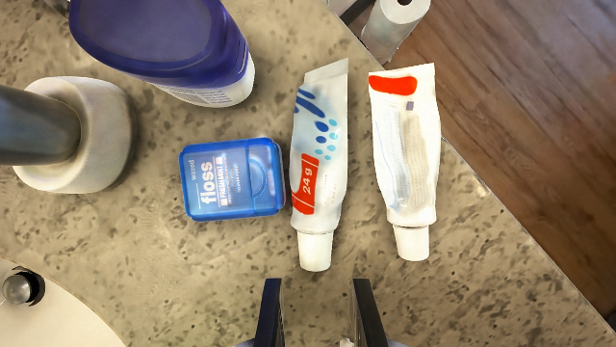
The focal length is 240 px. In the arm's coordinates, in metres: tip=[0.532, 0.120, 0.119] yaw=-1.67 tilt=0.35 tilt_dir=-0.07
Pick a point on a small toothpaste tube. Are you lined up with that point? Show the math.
Small toothpaste tube: at (315, 198)
Where the gripper would land: (315, 261)
Offset right in the image ≈ 0.000 m
Offset up in the image ≈ 0.040 m
Image right, in the arm's axes = (cos(yaw), sin(yaw)) = (cos(-1.67), sin(-1.67)) = (-0.099, -0.995)
Image up, in the arm's axes = (-sin(yaw), cos(yaw)) = (0.995, -0.099)
Move = offset right · image right + offset up · image up = 0.000 · (-0.099, -0.995) + 0.040 · (0.995, -0.099) = (0.040, -0.004) m
Target = tip + move = (0.532, 0.120) + (0.040, -0.004) = (0.572, 0.116) m
Distance to move = √(0.040² + (-0.004)²) = 0.040 m
Lined up (within 0.02 m)? 0.040 ≥ 0.02, so no
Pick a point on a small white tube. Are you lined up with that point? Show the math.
Small white tube: at (407, 91)
Where the gripper would land: (315, 261)
Offset right in the image ≈ 0.049 m
Offset up in the image ≈ 0.095 m
Image right, in the arm's axes = (cos(yaw), sin(yaw)) = (cos(-1.67), sin(-1.67)) = (-0.099, -0.995)
Image up, in the arm's axes = (-sin(yaw), cos(yaw)) = (0.995, -0.099)
Move = offset right · image right + offset up · image up = 0.049 · (-0.099, -0.995) + 0.095 · (0.995, -0.099) = (0.090, -0.058) m
Target = tip + move = (0.532, 0.120) + (0.090, -0.058) = (0.622, 0.062) m
Distance to move = √(0.090² + (-0.058)²) = 0.107 m
Lined up (within 0.02 m)? 0.107 ≥ 0.02, so no
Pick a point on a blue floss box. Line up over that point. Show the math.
Blue floss box: at (234, 176)
Where the gripper would land: (315, 261)
Offset right in the image ≈ -0.041 m
Offset up in the image ≈ 0.050 m
Image right, in the arm's axes = (cos(yaw), sin(yaw)) = (cos(-1.67), sin(-1.67)) = (-0.099, -0.995)
Image up, in the arm's axes = (-sin(yaw), cos(yaw)) = (0.995, -0.099)
Move = offset right · image right + offset up · image up = -0.041 · (-0.099, -0.995) + 0.050 · (0.995, -0.099) = (0.054, 0.036) m
Target = tip + move = (0.532, 0.120) + (0.054, 0.036) = (0.586, 0.156) m
Distance to move = √(0.054² + 0.036²) = 0.065 m
Lined up to begin with (within 0.02 m)? 0.065 ≥ 0.02, so no
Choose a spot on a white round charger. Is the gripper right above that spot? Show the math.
White round charger: at (112, 141)
Where the gripper would land: (315, 261)
Offset right in the image ≈ -0.103 m
Offset up in the image ≈ 0.068 m
Image right, in the arm's axes = (cos(yaw), sin(yaw)) = (cos(-1.67), sin(-1.67)) = (-0.099, -0.995)
Image up, in the arm's axes = (-sin(yaw), cos(yaw)) = (0.995, -0.099)
Move = offset right · image right + offset up · image up = -0.103 · (-0.099, -0.995) + 0.068 · (0.995, -0.099) = (0.078, 0.096) m
Target = tip + move = (0.532, 0.120) + (0.078, 0.096) = (0.610, 0.216) m
Distance to move = √(0.078² + 0.096²) = 0.124 m
Lined up (within 0.02 m)? 0.124 ≥ 0.02, so no
